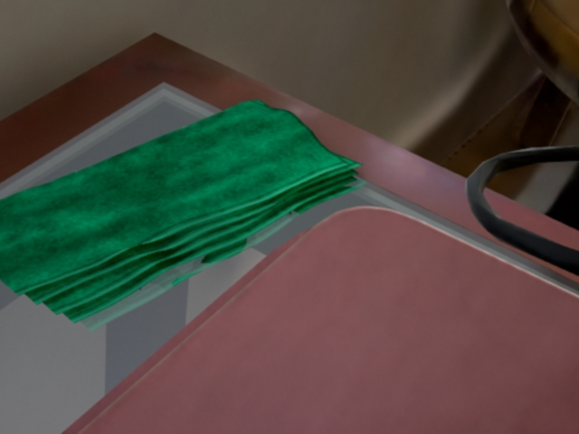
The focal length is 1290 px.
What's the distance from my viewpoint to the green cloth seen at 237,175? I'd say 74.7 centimetres.
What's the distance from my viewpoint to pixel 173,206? I'd say 72.0 centimetres.
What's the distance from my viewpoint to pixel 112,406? I'd say 56.5 centimetres.
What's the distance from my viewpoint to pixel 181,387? I'd say 57.4 centimetres.
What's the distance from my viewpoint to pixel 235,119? I'd say 79.1 centimetres.
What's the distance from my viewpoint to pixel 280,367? I'd say 59.1 centimetres.
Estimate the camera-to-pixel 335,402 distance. The camera is 57.7 centimetres from pixel 335,402.
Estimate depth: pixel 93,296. Close to 66.8 centimetres.
